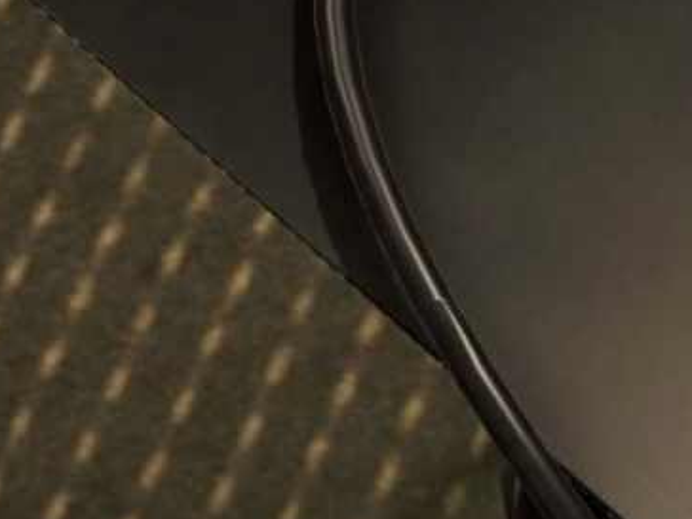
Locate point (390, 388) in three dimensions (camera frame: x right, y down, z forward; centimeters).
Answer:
(1.6, 4.5, 129.1)

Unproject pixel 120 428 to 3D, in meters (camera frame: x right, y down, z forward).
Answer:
(-0.079, 0.059, 1.283)

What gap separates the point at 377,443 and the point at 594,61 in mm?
806

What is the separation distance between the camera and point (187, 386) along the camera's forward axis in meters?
1.291

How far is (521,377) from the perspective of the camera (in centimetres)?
45.7

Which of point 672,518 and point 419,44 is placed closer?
point 672,518

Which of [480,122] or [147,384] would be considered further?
[147,384]

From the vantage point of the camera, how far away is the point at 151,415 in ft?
4.218

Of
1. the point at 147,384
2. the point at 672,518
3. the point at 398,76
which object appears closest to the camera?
the point at 672,518

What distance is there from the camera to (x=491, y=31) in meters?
0.482

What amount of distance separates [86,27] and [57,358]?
82.1 cm

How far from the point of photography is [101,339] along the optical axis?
1.300 meters

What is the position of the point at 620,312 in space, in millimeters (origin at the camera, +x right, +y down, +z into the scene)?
(34, 7, 462)

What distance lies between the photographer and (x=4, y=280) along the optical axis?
131.2 cm

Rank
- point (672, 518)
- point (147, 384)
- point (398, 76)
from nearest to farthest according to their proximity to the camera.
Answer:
point (672, 518), point (398, 76), point (147, 384)

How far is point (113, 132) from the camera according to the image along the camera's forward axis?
134.3 centimetres

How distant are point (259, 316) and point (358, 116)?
0.845 m

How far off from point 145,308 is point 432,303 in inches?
33.88

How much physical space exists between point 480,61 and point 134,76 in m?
0.045

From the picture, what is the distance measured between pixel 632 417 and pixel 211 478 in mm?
825

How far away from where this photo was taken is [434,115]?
0.475m

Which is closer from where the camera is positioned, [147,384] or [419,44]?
[419,44]

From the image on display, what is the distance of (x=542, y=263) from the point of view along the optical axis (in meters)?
0.465
